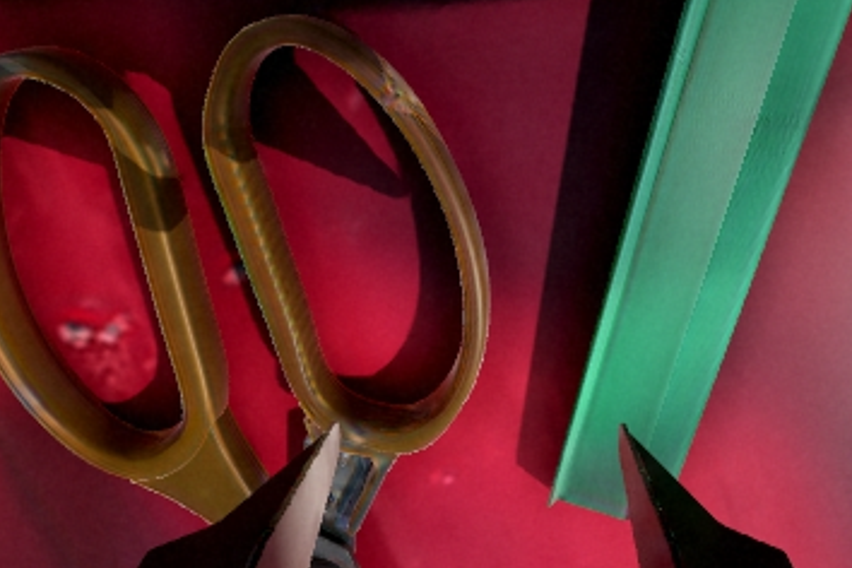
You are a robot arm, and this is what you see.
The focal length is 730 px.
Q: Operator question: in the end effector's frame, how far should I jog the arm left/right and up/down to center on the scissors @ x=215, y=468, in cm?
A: left 5.8 / down 3.3
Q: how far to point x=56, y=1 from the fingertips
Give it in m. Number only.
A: 0.114
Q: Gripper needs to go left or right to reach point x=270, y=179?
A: left
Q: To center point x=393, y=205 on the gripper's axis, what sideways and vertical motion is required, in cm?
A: left 1.9 / up 2.2
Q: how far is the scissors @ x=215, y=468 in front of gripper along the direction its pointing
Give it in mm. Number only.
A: 37
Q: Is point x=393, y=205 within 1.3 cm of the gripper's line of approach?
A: no
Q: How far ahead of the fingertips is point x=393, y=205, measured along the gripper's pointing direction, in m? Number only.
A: 0.047
